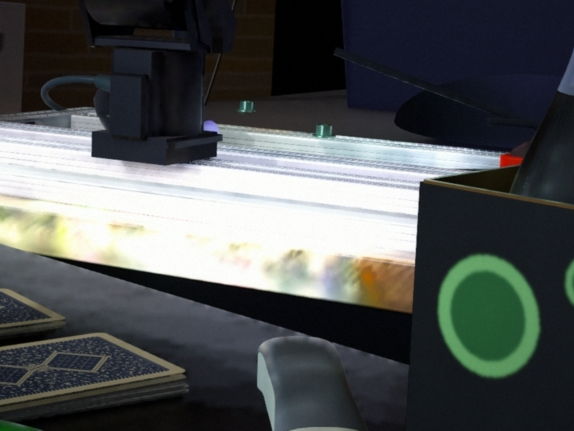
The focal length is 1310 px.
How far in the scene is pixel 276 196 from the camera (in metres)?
0.83

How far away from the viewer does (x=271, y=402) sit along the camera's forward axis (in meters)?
0.28

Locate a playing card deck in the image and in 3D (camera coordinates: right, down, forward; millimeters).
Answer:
[43, 414], at (-81, 66, 439)

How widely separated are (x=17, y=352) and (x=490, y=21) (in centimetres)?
94.2

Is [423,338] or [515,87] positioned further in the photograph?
[515,87]

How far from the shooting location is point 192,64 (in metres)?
0.85

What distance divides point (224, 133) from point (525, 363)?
0.87m

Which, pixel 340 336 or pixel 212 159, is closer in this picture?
pixel 340 336

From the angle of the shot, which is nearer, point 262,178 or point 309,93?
point 262,178

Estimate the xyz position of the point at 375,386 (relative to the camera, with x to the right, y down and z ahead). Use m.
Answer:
(0.033, 0.064, 0.489)

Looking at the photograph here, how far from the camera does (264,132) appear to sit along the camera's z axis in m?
1.07

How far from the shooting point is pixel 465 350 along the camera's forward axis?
220 millimetres

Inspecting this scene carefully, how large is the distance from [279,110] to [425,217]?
1.16 metres

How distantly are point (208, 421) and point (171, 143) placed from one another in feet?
1.34

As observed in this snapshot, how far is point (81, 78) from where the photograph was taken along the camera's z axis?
3.374 feet

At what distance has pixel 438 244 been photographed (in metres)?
0.22

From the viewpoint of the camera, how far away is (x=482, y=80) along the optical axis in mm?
1092

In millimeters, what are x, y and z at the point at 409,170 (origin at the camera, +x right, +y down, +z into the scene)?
(81, -30, 868)
